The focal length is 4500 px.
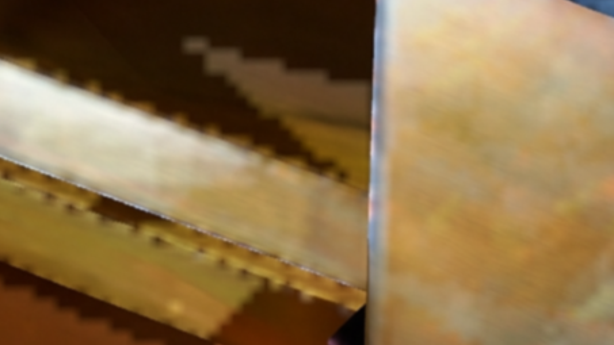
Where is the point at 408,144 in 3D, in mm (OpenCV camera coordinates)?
(12, -3, 514)

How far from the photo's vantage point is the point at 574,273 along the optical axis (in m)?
0.515

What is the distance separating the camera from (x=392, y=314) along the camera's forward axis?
537mm

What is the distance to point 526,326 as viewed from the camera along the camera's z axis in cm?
52.6

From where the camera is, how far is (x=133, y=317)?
76.7 cm

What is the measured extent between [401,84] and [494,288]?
1.21 inches

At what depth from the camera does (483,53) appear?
1.632 feet

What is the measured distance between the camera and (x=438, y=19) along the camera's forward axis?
0.497 m

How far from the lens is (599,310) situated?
1.697 feet

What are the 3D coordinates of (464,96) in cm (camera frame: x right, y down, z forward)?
(1.8, -0.8, 50.4)

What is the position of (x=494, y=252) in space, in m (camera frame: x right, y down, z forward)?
(0.022, 0.009, 0.520)

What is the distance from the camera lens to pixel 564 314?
1.709 feet

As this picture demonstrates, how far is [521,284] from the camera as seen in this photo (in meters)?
0.521
